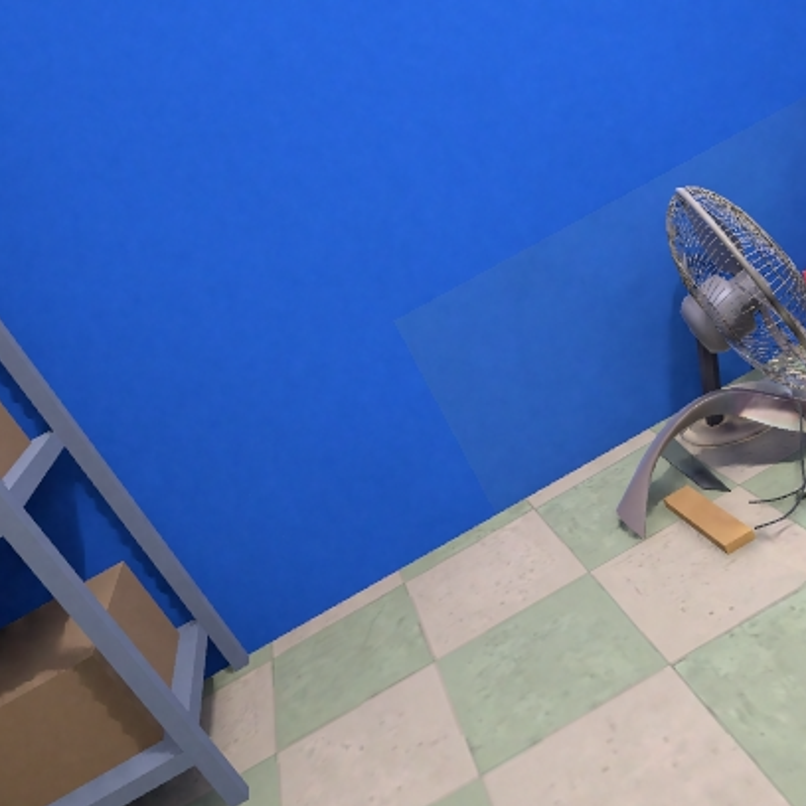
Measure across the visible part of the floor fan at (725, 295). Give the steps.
Physical span ≈ 20.8 cm
Edges: (681, 308), (800, 274)
Apparent span = √((800 − 681)² + (308 − 274)²) = 124 px
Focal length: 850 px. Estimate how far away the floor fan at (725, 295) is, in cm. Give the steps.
Distance = focal length × physical span ÷ apparent span = 850 × 20.8 ÷ 124 = 142.6 cm
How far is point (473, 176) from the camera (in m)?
1.510
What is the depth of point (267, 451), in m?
1.582
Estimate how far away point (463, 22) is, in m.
1.425
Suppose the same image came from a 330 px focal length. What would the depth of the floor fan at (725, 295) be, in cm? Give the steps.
Distance = focal length × physical span ÷ apparent span = 330 × 20.8 ÷ 124 = 55.4 cm
